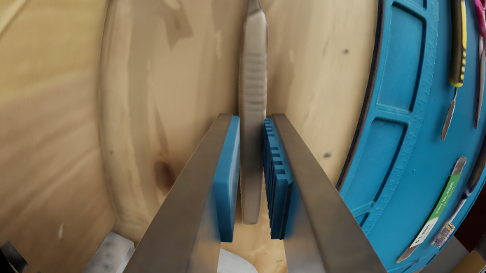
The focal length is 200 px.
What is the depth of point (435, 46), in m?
0.070
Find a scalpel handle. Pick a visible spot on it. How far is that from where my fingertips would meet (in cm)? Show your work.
Where the fingertips would meet: pixel (251, 139), depth ≈ 8.5 cm
Scalpel handle: pixel (251, 191), depth ≈ 8.8 cm
Ahead = object depth − fingertip depth = 8.8 − 8.5 = 0.3 cm
Right of the fingertips ≈ 0.0 cm
Down from the fingertips ≈ 2.6 cm
Distance = √(ahead² + right² + down²) = √(0.3² + 0.0² + 2.6²) = 2.6 cm
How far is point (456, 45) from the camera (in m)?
0.065
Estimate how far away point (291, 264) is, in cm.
3.2
